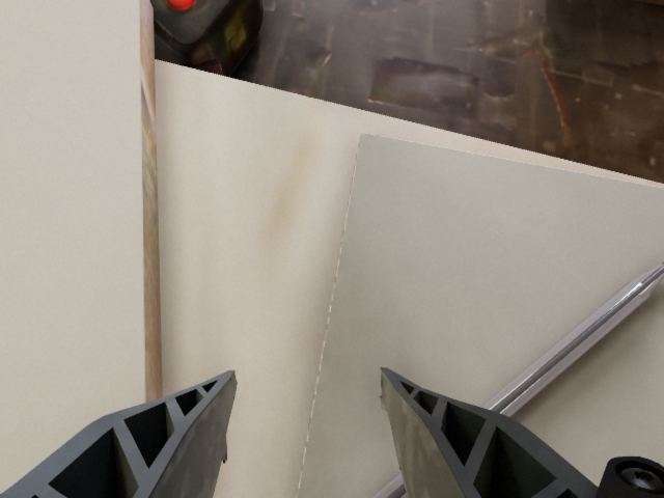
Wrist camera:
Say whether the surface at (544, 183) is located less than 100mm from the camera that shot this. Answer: no
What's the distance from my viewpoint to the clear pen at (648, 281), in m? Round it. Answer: ~0.15m
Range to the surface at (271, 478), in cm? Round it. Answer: ~16cm
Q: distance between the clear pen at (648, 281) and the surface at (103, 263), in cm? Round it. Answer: ~18cm
